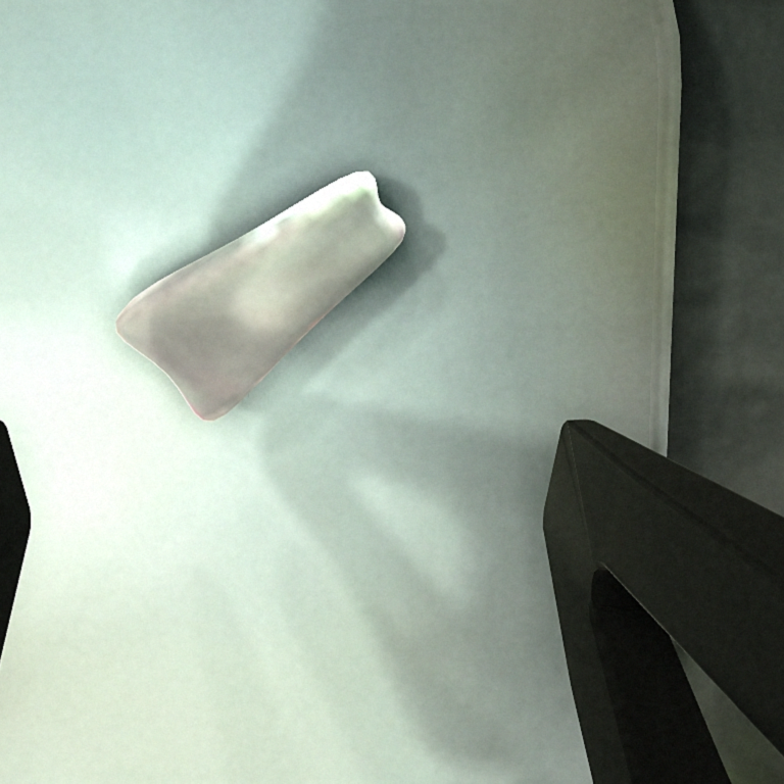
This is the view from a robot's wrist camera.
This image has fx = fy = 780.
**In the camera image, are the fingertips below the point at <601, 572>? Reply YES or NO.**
NO

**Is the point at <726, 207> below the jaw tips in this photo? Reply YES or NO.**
NO

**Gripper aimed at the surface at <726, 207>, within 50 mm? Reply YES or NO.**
NO

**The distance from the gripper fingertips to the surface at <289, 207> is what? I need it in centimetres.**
3.9

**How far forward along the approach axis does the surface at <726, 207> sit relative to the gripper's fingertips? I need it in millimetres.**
65

